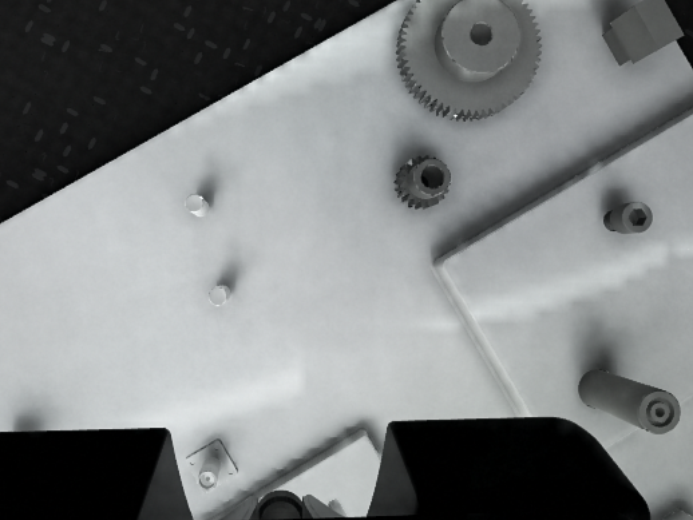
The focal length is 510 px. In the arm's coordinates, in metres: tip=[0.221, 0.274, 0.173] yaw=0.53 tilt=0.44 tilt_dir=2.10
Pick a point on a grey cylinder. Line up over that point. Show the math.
Grey cylinder: at (644, 399)
Spot straight below the gripper: (277, 425)
Offset right in the picture ≈ 0.132 m
Offset up in the picture ≈ 0.021 m
Picture right, in the arm's axes = (cos(yaw), sin(yaw)) = (cos(0.53), sin(0.53)) = (0.863, 0.506)
Picture up, in the arm's axes = (-sin(yaw), cos(yaw)) = (-0.506, 0.863)
Move = offset right × picture right + offset up × picture up = 0.132 × (0.863, 0.506) + 0.021 × (-0.506, 0.863) = (0.103, 0.085) m
Target = tip + move = (0.221, 0.274) + (0.103, 0.085) = (0.324, 0.359) m
Length of the move = √(0.103² + 0.085²) = 0.134 m
Lined up to begin with (within 0.02 m)? 0.134 ≥ 0.02, so no
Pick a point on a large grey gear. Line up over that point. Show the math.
Large grey gear: at (476, 22)
Spot straight below the gripper: (277, 425)
Offset right in the picture ≈ 0.087 m
Offset up in the picture ≈ 0.172 m
Picture right, in the arm's axes = (cos(yaw), sin(yaw)) = (cos(0.53), sin(0.53)) = (0.863, 0.506)
Picture up, in the arm's axes = (-sin(yaw), cos(yaw)) = (-0.506, 0.863)
Move = offset right × picture right + offset up × picture up = 0.087 × (0.863, 0.506) + 0.172 × (-0.506, 0.863) = (-0.012, 0.192) m
Target = tip + move = (0.221, 0.274) + (-0.012, 0.192) = (0.209, 0.466) m
Length of the move = √((-0.012)² + 0.192²) = 0.192 m
Lined up to begin with (within 0.02 m)? 0.192 ≥ 0.02, so no
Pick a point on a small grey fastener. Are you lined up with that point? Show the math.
Small grey fastener: at (637, 211)
Spot straight below the gripper: (277, 425)
Offset right in the picture ≈ 0.149 m
Offset up in the picture ≈ 0.091 m
Picture right, in the arm's axes = (cos(yaw), sin(yaw)) = (cos(0.53), sin(0.53)) = (0.863, 0.506)
Picture up, in the arm's axes = (-sin(yaw), cos(yaw)) = (-0.506, 0.863)
Move = offset right × picture right + offset up × picture up = 0.149 × (0.863, 0.506) + 0.091 × (-0.506, 0.863) = (0.083, 0.154) m
Target = tip + move = (0.221, 0.274) + (0.083, 0.154) = (0.304, 0.428) m
Length of the move = √(0.083² + 0.154²) = 0.175 m
Lined up (within 0.02 m)? 0.175 ≥ 0.02, so no
